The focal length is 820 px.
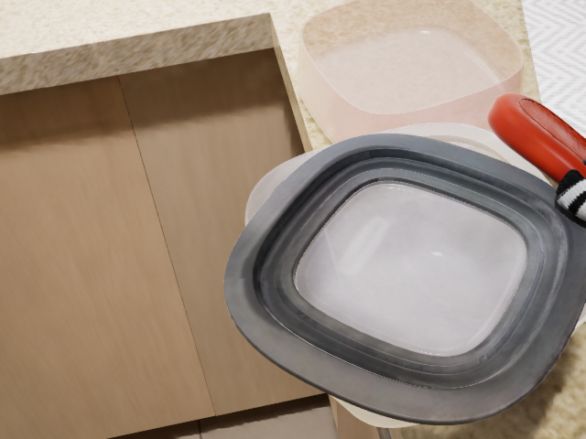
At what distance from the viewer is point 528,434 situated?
45.6 cm

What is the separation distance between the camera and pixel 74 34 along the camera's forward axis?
73.8 centimetres

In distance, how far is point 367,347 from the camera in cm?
38.4

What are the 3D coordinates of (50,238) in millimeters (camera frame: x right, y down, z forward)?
(-280, 22, 948)

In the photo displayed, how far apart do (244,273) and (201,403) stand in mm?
914

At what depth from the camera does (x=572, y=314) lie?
0.390 meters

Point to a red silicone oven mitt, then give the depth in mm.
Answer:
(552, 145), 450 mm

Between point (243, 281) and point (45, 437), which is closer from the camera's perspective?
point (243, 281)

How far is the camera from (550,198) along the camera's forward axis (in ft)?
1.454

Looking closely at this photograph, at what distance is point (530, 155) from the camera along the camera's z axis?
1.495 feet

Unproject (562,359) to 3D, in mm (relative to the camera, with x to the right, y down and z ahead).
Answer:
(160, 83, 485)

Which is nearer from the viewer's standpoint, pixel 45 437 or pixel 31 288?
pixel 31 288

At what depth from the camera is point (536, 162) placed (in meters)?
0.454

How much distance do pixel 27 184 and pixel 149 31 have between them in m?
0.252

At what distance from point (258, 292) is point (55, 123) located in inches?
19.37

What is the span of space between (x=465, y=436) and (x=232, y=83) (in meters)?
0.485

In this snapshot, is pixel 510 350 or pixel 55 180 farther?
pixel 55 180

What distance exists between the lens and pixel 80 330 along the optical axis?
1.086 meters
